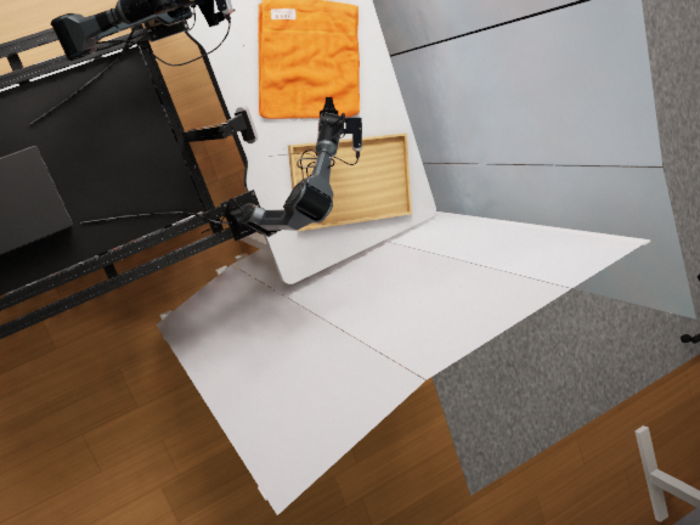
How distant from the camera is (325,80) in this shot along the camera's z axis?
206.5 centimetres

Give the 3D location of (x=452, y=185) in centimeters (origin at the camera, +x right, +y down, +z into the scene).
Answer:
(36.2, -27.4, 238.2)

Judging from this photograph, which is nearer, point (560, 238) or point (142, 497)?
point (560, 238)

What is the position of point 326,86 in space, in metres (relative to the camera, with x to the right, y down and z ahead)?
(-0.075, -0.550, 2.073)

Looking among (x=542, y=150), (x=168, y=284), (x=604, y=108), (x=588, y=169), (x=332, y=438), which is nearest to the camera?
(x=332, y=438)

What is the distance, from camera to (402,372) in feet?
4.734

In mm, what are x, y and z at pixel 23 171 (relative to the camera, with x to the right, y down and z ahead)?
(-853, -237, 1679)

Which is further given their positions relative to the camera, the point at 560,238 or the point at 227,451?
the point at 227,451

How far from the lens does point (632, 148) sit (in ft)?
5.299

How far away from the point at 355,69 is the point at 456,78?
323mm

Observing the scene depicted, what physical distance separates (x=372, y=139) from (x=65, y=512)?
197.0 cm

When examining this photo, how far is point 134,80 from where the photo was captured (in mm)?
1826

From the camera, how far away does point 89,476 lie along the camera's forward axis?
105.90 inches

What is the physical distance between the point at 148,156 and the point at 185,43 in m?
0.922

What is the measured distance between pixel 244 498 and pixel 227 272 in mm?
1078

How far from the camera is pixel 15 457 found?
2.554 m

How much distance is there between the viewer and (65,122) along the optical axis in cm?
176.6

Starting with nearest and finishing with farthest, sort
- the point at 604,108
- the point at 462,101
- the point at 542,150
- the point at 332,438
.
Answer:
the point at 332,438 → the point at 604,108 → the point at 542,150 → the point at 462,101

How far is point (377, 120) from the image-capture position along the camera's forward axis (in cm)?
217.6

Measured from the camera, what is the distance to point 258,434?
1557 millimetres

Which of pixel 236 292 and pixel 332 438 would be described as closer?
pixel 332 438

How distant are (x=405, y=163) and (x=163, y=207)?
0.812 m

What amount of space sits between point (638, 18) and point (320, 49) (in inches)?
36.26
